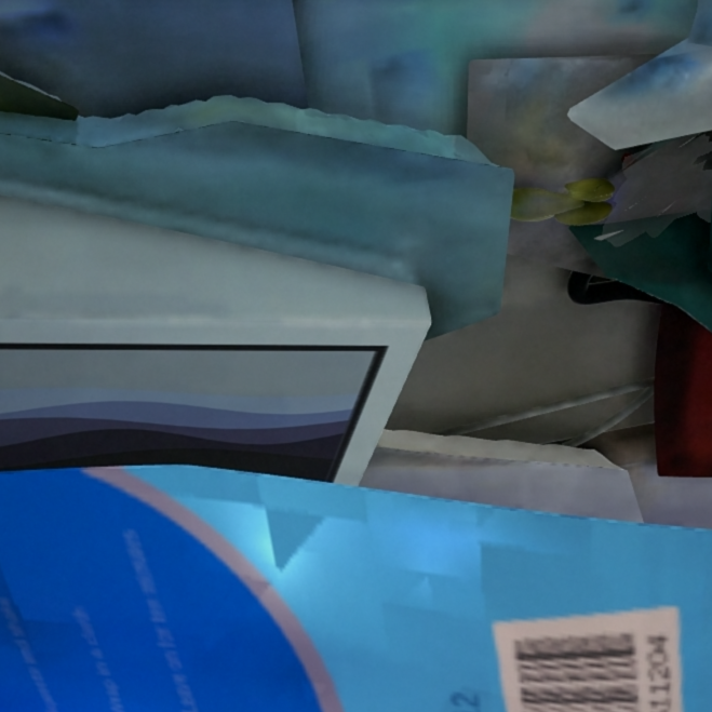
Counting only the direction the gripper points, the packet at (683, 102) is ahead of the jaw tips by 13 cm.
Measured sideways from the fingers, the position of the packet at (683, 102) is 6 cm right.
